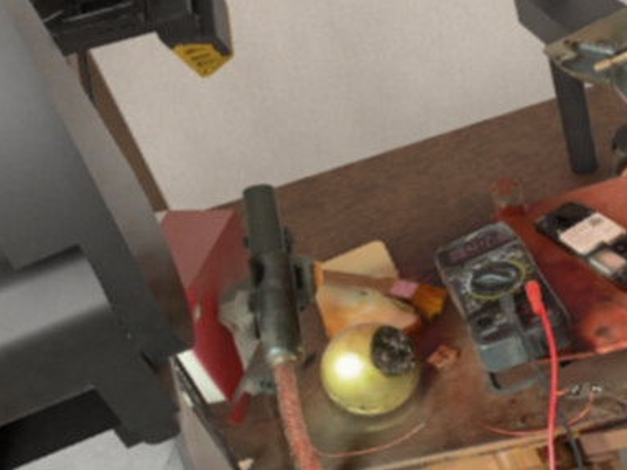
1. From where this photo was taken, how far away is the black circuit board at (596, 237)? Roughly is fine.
0.77 meters
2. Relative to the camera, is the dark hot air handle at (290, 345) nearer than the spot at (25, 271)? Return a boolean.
false
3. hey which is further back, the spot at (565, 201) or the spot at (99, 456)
the spot at (565, 201)
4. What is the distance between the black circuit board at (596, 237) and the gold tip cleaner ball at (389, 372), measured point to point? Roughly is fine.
0.20 meters
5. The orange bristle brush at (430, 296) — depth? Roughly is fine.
0.81 meters
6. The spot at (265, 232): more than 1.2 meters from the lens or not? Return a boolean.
false
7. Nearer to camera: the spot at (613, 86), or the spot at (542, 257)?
the spot at (613, 86)
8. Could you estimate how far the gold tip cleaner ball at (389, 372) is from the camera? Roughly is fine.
0.71 meters
